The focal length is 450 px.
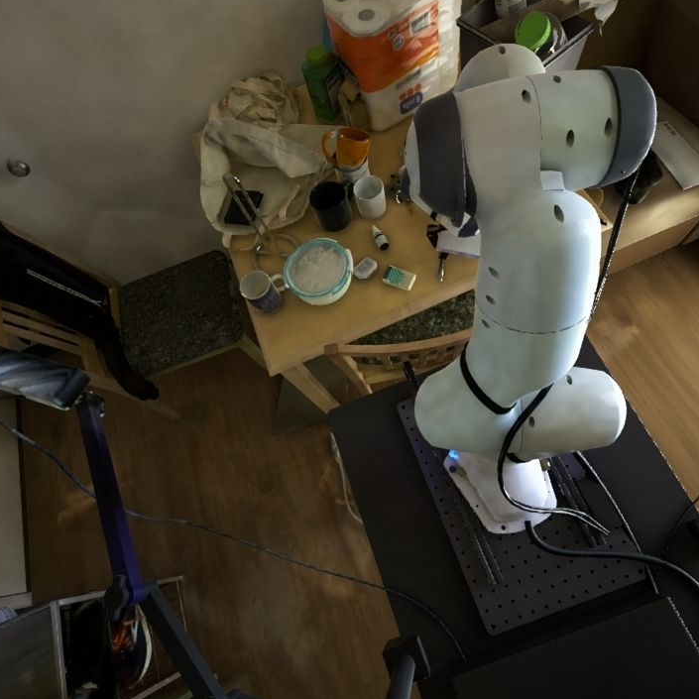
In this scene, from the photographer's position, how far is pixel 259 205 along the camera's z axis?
4.159 feet

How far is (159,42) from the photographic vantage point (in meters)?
1.21

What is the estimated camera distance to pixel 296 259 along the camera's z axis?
111.2cm

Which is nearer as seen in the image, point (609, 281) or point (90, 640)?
point (90, 640)

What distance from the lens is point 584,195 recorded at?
1111mm

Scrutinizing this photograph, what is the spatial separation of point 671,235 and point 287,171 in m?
1.43

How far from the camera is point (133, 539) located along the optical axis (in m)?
1.81

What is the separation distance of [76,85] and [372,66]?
81.5 cm

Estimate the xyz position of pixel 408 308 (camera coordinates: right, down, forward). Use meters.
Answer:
(0.144, -0.100, 1.093)

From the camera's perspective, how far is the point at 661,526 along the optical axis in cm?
84.1

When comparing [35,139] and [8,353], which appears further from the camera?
[35,139]

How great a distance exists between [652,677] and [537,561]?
21.4cm

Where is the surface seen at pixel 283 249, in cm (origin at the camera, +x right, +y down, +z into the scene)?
(-18.0, -27.3, 122.1)

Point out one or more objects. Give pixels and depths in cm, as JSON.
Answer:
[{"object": "flat white rectangle", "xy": [674, 157], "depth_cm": 142.0}, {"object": "black mug", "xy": [326, 200], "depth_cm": 121.7}, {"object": "cream cloth bag", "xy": [268, 91], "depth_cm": 129.7}, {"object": "blue patterned mug", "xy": [254, 285], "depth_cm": 114.1}, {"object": "round food container", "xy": [317, 268], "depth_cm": 109.2}]

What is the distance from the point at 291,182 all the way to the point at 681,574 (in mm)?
1248

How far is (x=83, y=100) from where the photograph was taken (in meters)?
1.27

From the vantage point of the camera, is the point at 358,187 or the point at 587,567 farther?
the point at 358,187

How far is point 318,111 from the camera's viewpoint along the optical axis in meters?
1.33
